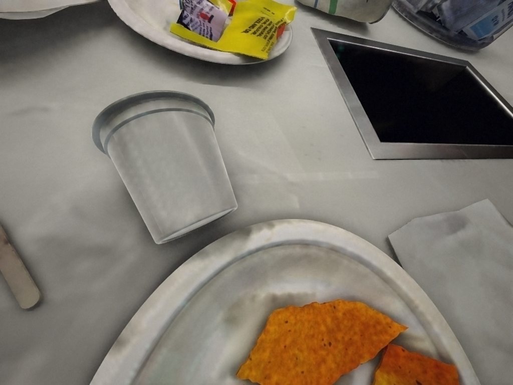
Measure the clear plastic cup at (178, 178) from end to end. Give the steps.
True size ≈ 5.3 cm
Edges: (136, 93), (203, 227)
Size in the image = √((203 − 136)² + (227 − 93)²) = 150 px
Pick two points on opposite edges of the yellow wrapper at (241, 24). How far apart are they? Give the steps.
True size ≈ 8.1 cm
Edges: (180, 14), (282, 32)
Size in the image = √((282 − 180)² + (32 − 14)²) = 104 px
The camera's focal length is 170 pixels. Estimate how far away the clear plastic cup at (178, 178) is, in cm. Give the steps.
Distance = focal length × true size / size in the image = 170 × 5.3 / 150 = 6.0 cm
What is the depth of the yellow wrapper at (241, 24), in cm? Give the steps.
Distance = focal length × true size / size in the image = 170 × 8.1 / 104 = 13.2 cm
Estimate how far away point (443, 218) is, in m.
0.123
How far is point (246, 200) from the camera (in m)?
0.102
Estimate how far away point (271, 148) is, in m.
0.122
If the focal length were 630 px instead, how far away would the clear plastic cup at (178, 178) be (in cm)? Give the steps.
Distance = focal length × true size / size in the image = 630 × 5.3 / 150 = 22.3 cm
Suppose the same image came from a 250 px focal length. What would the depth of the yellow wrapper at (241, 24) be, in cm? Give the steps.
Distance = focal length × true size / size in the image = 250 × 8.1 / 104 = 19.5 cm
